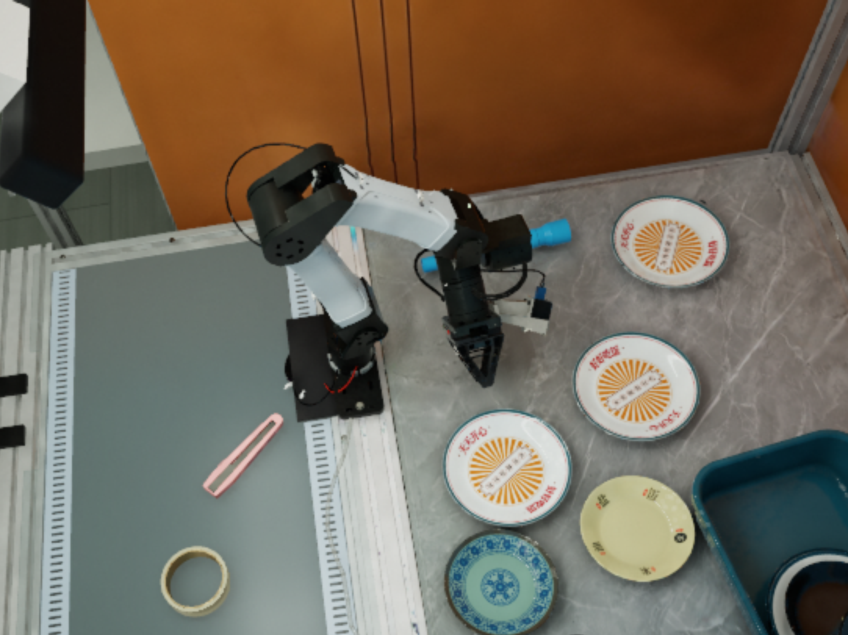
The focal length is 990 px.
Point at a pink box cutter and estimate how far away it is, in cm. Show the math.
Position in the image: (235, 463)
Edges: (208, 492), (282, 417)
Span in pixels = √((282 - 208)² + (492 - 417)²) = 105 px
True span ≈ 15.3 cm
Depth = focal length × true span / span in pixels = 990 × 15.3 / 105 = 144.3 cm
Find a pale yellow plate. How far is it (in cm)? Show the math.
Position in the image: (629, 532)
Edges: (597, 488), (678, 569)
Span in pixels = √((678 - 597)² + (569 - 488)²) = 115 px
True span ≈ 14.6 cm
Depth = focal length × true span / span in pixels = 990 × 14.6 / 115 = 125.7 cm
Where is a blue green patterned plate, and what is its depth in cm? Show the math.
Position in the image: (520, 574)
Edges: (444, 584), (558, 584)
Span in pixels = 558 - 444 = 114 px
True span ≈ 14.6 cm
Depth = focal length × true span / span in pixels = 990 × 14.6 / 114 = 126.8 cm
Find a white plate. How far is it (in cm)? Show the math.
Position in the image: (495, 468)
Edges: (442, 467), (572, 467)
Span in pixels = 572 - 442 = 130 px
True span ≈ 17.8 cm
Depth = focal length × true span / span in pixels = 990 × 17.8 / 130 = 135.6 cm
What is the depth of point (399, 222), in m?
1.212
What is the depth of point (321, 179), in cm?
115.1
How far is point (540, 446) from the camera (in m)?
1.399
